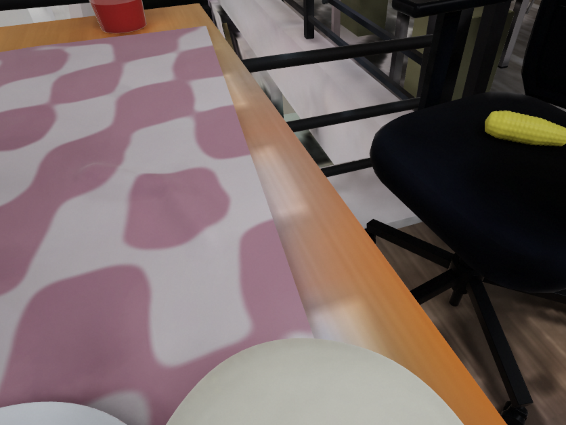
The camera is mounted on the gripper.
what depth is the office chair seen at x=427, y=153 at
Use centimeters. About 76.6cm.
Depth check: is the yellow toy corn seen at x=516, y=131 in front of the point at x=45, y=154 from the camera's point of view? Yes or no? No.
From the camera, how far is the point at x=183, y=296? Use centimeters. About 23.8cm.
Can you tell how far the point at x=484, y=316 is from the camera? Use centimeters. About 90.9cm.
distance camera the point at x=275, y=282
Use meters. About 0.242m.
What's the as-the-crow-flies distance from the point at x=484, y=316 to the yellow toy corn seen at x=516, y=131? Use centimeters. About 44.0cm.
